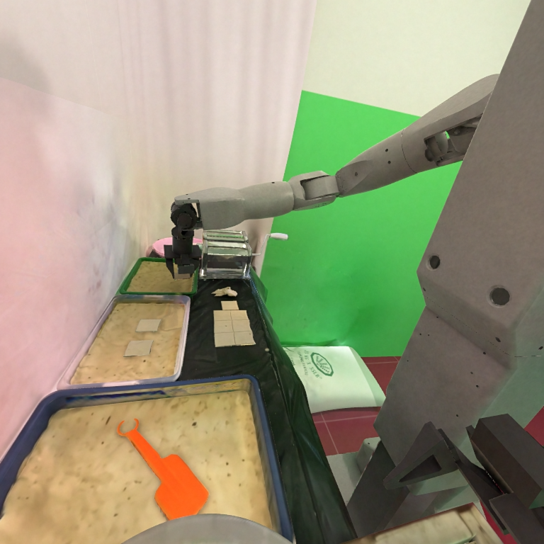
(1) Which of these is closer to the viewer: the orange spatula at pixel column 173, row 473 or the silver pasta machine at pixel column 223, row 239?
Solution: Comparing the orange spatula at pixel column 173, row 473 with the silver pasta machine at pixel column 223, row 239, the nearer to the camera is the orange spatula.
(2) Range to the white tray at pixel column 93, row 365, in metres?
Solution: The depth of the white tray at pixel column 93, row 365 is 0.518 m.
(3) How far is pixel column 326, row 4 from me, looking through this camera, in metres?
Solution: From the lens, pixel column 326, row 4 is about 1.022 m away.
